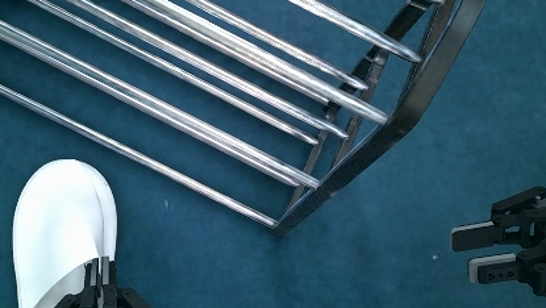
Is the spot at pixel (26,73) out past 1 meter from the camera?
A: Yes B: No
B
the spot at pixel (163,177) further than 1 meter from cam
A: No B: Yes
A
Determine whether the spot at pixel (254,229) is positioned at a distance of less than 1 meter from the camera.
A: Yes B: No
A
Please report the distance between the lens and the spot at pixel (107,54).
A: 1.776 meters B: 0.811 meters
B
Tell me the distance from the viewpoint to the spot at pixel (469,144).
A: 1.580 meters B: 0.892 meters C: 2.798 meters D: 4.956 meters
B
